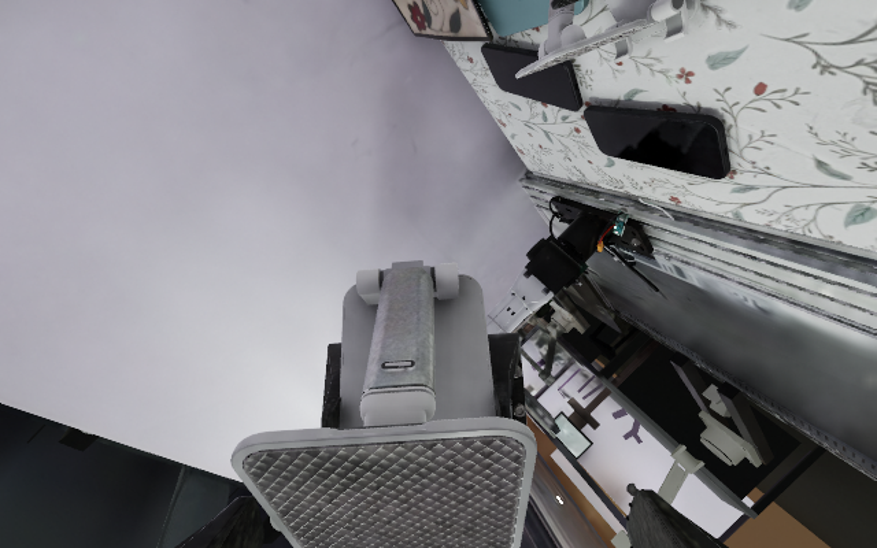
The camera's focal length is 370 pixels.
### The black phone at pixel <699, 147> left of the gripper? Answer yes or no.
No.

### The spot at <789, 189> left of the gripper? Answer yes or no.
No.

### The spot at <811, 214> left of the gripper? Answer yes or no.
No.

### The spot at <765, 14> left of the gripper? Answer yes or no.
No.

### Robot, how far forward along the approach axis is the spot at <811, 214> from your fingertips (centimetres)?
It's 23.9 centimetres.

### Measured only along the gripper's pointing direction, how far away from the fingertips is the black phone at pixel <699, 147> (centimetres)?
About 28.1 centimetres along the axis.

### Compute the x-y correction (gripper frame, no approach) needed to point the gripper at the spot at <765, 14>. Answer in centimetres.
Move the gripper 19.4 centimetres to the right and 15.7 centimetres up.

